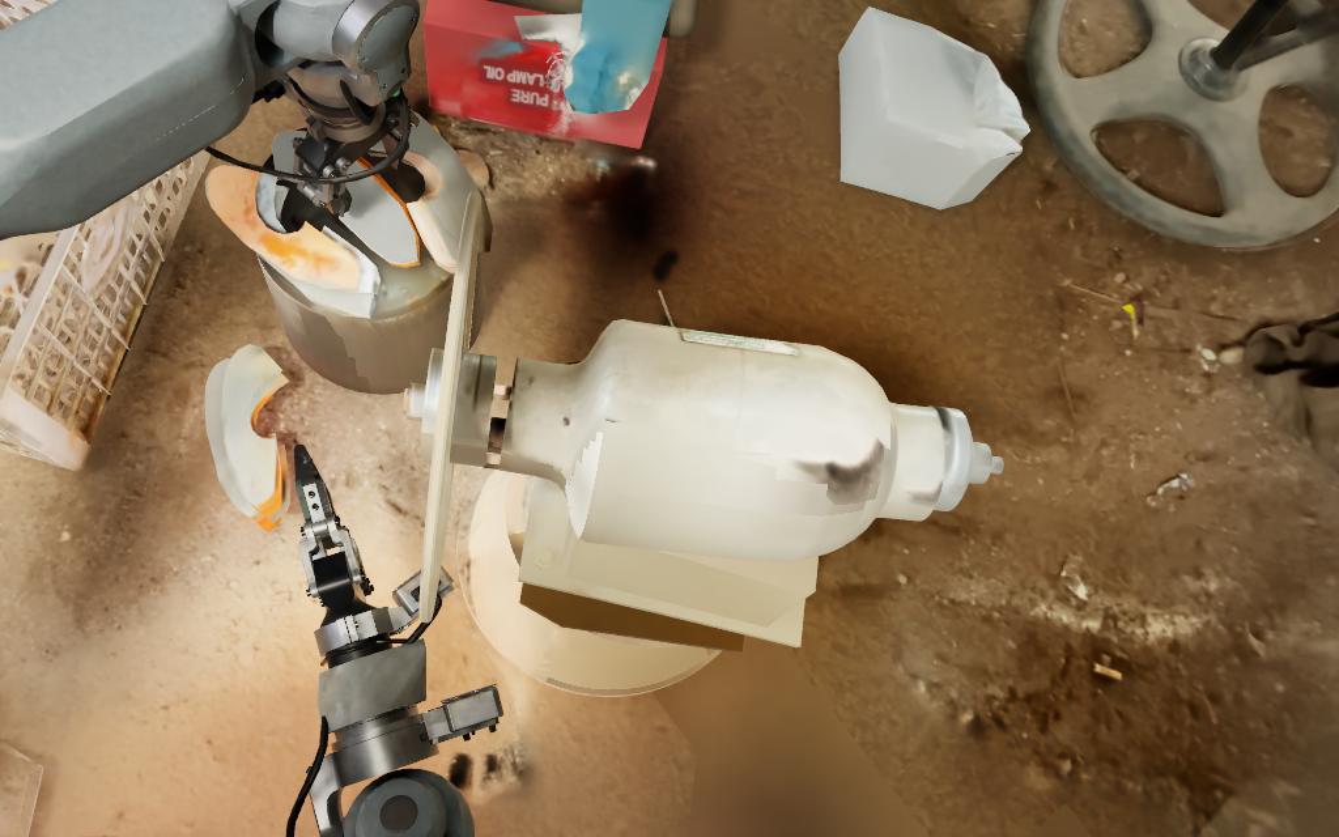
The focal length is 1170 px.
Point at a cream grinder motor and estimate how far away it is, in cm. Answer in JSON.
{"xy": [697, 444], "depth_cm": 70.9}
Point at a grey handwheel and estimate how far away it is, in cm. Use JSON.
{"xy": [1174, 72], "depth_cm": 146.2}
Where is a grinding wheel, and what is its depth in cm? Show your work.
Position in the image: (457, 417)
Endpoints: (423, 622), (471, 192)
Size in the image = sqrt((471 - 423)**2 + (622 - 192)**2) = 433 px
Actual size ~ 25.5 cm
Depth = focal length * actual size / size in the image = 1170 * 25.5 / 433 = 68.9 cm
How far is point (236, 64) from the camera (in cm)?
65.9
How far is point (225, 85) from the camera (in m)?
0.66
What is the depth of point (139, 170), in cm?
66.6
